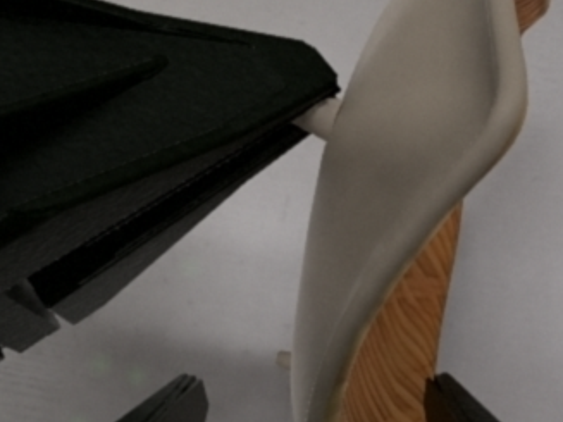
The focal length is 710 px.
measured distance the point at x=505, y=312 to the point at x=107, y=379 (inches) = 7.2
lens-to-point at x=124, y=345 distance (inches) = 13.2
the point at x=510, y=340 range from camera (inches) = 12.0
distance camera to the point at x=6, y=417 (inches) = 13.1
